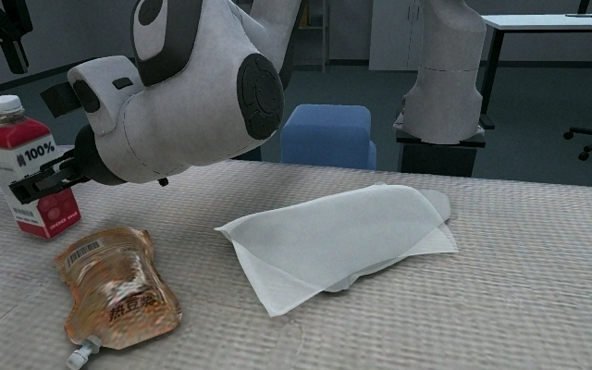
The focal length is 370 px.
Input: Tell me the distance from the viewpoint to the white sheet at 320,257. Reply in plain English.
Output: The range from the camera to the white sheet at 320,257 is 16.1 inches.
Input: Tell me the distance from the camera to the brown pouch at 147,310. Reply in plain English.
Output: The distance between the lens and the brown pouch at 147,310 is 14.5 inches.
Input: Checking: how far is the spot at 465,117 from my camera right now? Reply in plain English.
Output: The distance between the lens and the spot at 465,117 is 29.0 inches.
